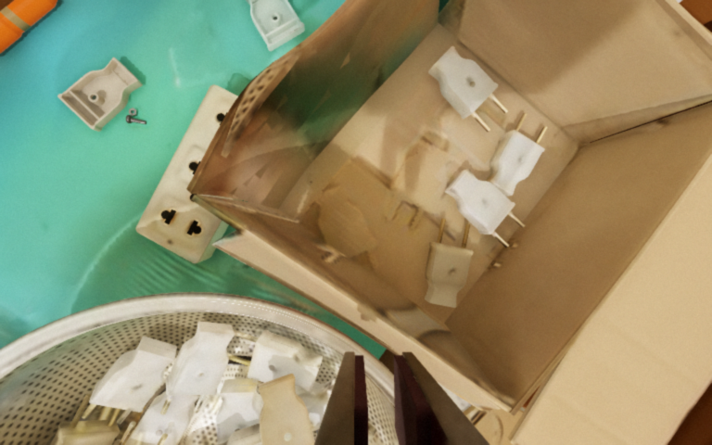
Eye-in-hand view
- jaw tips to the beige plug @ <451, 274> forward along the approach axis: 10.9 centimetres
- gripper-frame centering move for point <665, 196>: 13.8 centimetres right, 7.4 centimetres up
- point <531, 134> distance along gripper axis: 11.7 centimetres
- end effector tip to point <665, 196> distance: 16.0 centimetres
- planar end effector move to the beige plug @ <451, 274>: 5.9 centimetres right, 3.5 centimetres up
